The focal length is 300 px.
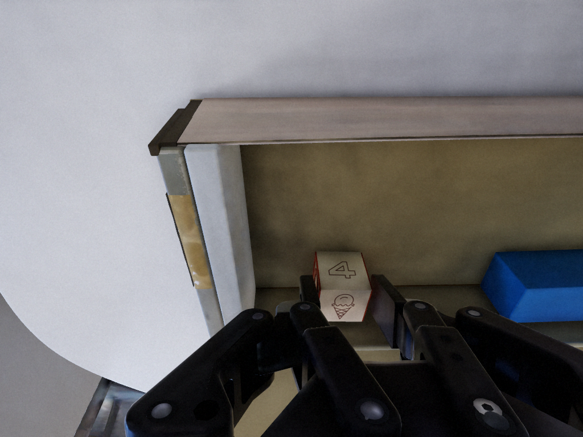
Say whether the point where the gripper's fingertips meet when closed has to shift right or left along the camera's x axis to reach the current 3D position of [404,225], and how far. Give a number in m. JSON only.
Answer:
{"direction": "right", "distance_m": 0.035}

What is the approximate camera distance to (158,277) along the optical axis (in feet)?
0.629

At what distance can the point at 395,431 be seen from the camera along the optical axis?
0.061 metres

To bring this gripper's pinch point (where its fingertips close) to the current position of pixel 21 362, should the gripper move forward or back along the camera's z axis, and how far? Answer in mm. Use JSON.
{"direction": "forward", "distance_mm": 896}

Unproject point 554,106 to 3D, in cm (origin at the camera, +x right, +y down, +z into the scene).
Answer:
(10.0, -4.2, 11.5)

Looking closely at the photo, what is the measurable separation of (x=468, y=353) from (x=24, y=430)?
4.627 feet

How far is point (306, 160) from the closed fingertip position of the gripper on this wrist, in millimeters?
75

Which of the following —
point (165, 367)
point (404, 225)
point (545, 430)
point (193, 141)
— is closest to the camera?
point (545, 430)

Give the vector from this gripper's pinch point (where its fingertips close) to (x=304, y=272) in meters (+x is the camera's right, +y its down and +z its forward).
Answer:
(-0.019, -0.007, 0.020)

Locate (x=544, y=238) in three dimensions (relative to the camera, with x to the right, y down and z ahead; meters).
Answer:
(0.146, 0.012, 0.175)

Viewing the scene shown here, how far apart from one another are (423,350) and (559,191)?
0.127 m

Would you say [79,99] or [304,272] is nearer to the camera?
[79,99]

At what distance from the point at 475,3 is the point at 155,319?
0.815ft

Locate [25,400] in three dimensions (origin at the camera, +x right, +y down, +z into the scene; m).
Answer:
(-0.886, 0.607, 1.007)

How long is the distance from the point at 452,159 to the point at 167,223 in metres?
0.149

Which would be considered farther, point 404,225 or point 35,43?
point 404,225

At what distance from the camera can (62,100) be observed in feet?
0.412

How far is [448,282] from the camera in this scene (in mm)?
196

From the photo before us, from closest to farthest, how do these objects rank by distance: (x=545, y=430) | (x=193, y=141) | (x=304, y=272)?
(x=545, y=430) < (x=193, y=141) < (x=304, y=272)

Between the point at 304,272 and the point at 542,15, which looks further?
the point at 304,272

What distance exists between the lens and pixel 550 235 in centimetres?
17.3

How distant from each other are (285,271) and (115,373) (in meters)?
0.199

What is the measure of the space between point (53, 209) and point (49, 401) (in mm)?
1301

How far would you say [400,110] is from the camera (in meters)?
0.112

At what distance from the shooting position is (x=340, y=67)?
4.73 inches

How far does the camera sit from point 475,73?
122 mm

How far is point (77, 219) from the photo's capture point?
0.163 metres
